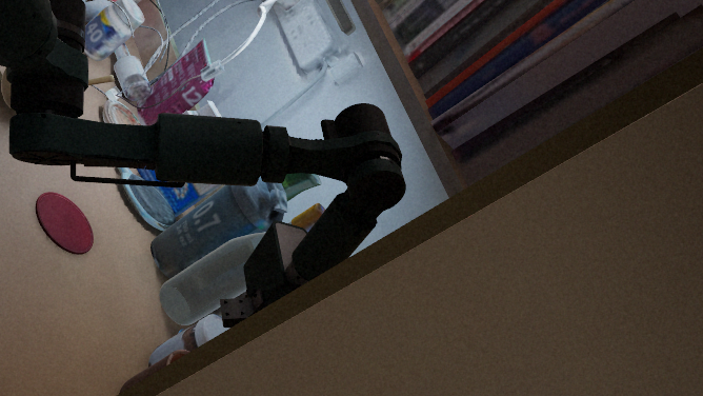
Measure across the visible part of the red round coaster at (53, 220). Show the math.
Real span ~ 9.4 cm
Edge pixels: (38, 197), (90, 249)
Span in the image = sqrt((90 - 38)**2 + (249 - 197)**2) = 74 px
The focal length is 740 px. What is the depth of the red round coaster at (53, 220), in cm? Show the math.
Distance = focal length * real span / span in the image = 740 * 9.4 / 74 = 94.0 cm
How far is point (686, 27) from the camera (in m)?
0.730
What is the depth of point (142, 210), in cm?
112.3
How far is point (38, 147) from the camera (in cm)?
59.9
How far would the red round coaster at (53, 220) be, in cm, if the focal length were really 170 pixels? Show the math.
Distance = focal length * real span / span in the image = 170 * 9.4 / 74 = 21.6 cm
